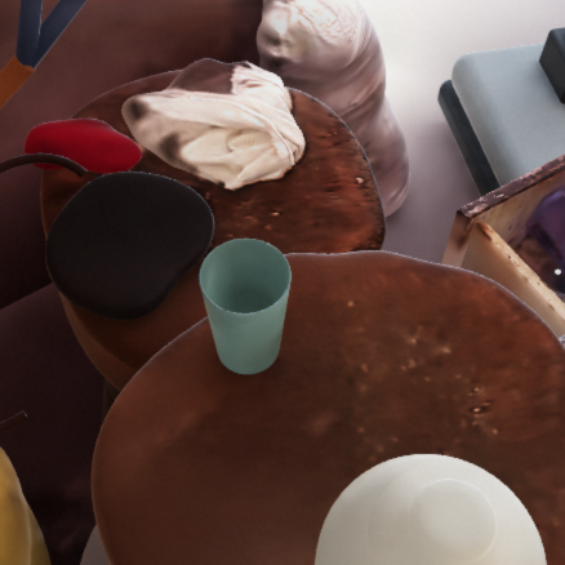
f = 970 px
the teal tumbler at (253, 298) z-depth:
89.4 centimetres
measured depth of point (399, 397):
89.7 centimetres
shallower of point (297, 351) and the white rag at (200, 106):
point (297, 351)
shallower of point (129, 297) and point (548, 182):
point (129, 297)
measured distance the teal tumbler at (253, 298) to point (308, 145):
41.9 centimetres
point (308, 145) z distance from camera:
126.1 centimetres
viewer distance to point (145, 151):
125.1 centimetres
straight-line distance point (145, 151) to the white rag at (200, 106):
9.2 centimetres
